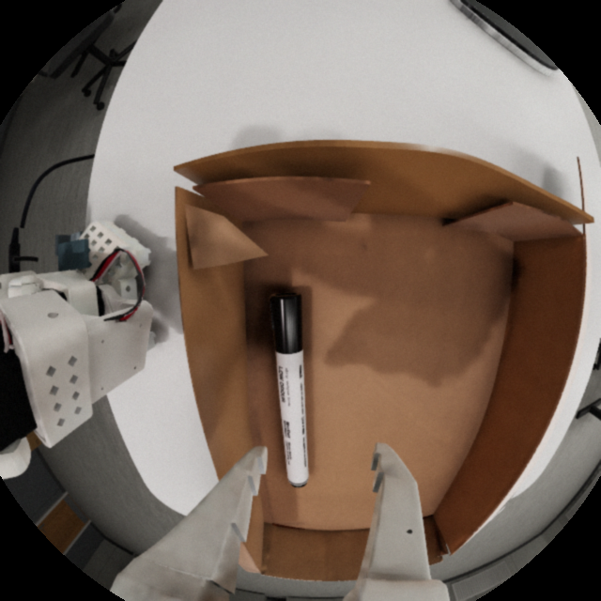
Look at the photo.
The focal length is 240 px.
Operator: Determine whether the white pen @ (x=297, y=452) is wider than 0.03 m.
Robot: no
